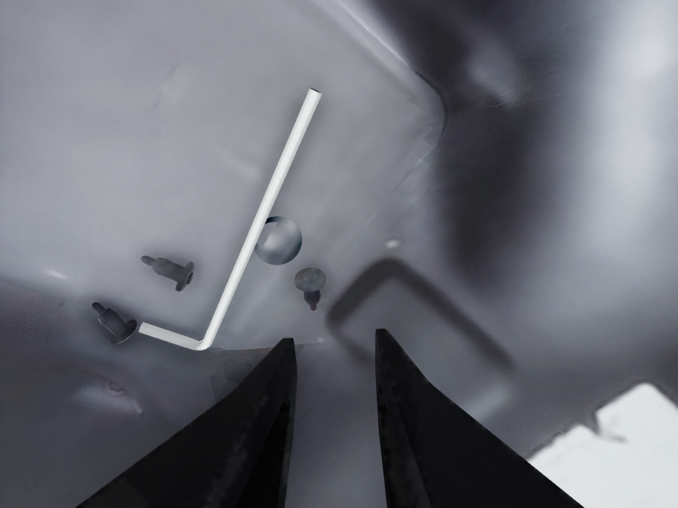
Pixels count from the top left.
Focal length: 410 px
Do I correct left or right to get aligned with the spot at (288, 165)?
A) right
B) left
B
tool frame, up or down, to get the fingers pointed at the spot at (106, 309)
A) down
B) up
A
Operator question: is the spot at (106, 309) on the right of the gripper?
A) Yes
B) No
B
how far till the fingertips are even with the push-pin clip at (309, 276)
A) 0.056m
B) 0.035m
B
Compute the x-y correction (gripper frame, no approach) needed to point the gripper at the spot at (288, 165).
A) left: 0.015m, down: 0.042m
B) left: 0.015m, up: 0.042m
B
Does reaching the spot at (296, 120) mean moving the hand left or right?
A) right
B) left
B
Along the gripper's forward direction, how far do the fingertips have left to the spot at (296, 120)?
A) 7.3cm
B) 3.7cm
B
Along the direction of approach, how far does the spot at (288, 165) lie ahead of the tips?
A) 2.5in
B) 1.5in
B
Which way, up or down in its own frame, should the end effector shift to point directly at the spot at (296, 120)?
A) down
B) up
B
